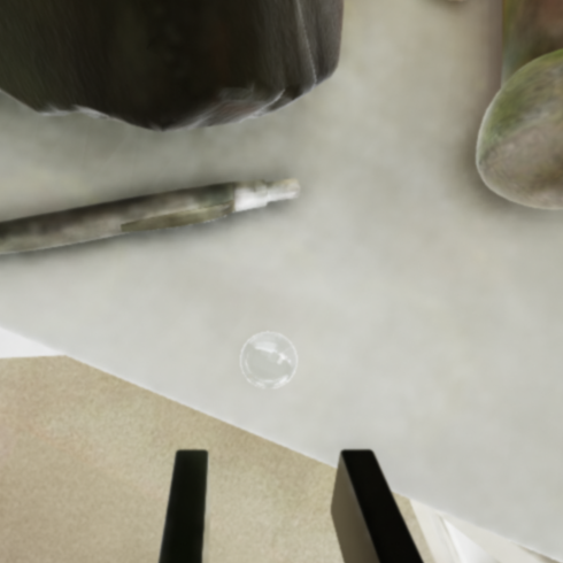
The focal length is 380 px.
in my own camera frame should I move up or down so I'm pointing straight at the spot at pixel column 306, row 40
Reply in plain English.
Should be up.
how far do the fingers have to go forward to get to the clear round disc
Give it in millimetres. Reply in plain English.
I'd say 41 millimeters.
Does the extended centerline of the gripper come within 40 millimeters of the spot at pixel column 519, row 534? (Y/N)
N
gripper pushed 10 millimeters where it points... still short of the spot at pixel column 306, row 40? (Y/N)
Y
How far ahead, along the approach direction, is the spot at pixel column 519, row 534 from the gripper fingers, in millimetres? Reply in plain English.
Approximately 19 millimeters.
